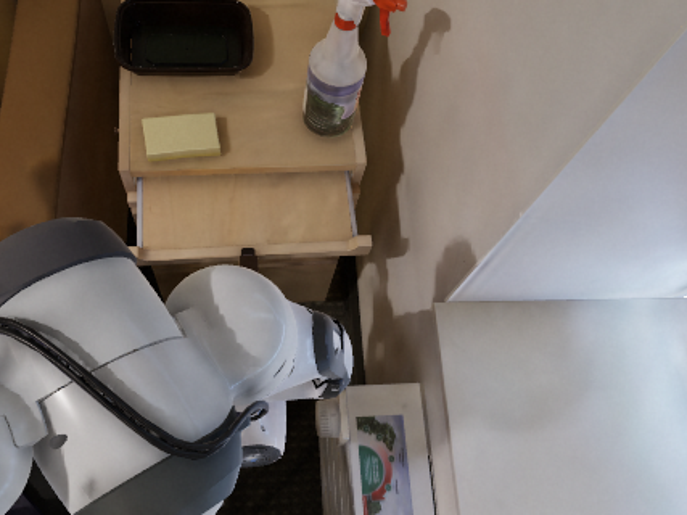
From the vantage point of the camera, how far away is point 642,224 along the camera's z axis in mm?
776

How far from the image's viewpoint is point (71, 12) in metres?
1.203

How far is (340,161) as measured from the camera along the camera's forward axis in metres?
1.109

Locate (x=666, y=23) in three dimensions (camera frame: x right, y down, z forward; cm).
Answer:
(23.2, -16.8, 48.7)

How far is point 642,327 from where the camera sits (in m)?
1.025

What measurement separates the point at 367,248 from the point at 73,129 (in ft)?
1.789

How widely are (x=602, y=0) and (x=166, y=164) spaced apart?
70.4cm

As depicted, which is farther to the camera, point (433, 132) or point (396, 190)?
point (396, 190)

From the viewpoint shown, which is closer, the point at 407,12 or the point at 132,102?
the point at 132,102

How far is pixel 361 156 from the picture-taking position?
1.112 metres

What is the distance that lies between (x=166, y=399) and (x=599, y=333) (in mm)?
781

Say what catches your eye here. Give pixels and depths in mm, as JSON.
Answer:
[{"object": "yellow sponge", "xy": [179, 135], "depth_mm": 1062}, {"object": "knob", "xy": [324, 424], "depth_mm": 1082}, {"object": "sticker", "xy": [383, 493], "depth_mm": 1039}, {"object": "spray bottle", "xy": [340, 73], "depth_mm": 977}]

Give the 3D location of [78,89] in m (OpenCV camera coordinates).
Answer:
(-0.466, -0.295, 1.196)

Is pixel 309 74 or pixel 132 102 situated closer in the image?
pixel 309 74

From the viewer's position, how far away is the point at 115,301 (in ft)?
1.333

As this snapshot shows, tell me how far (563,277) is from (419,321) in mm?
285

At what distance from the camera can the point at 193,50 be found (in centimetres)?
114.9

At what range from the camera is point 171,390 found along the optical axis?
1.321 ft
